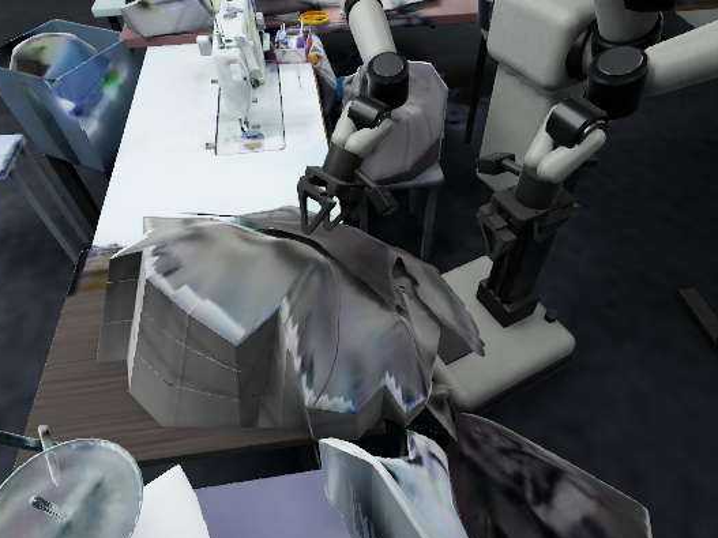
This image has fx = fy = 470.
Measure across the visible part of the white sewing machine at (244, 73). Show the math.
True size ≈ 21.3 cm
Endpoints: (211, 80), (279, 67)
Apparent size = √((279 − 211)² + (80 − 67)²) = 69 px
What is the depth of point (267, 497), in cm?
69.2
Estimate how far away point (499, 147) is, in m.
1.018
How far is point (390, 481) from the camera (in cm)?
44.7
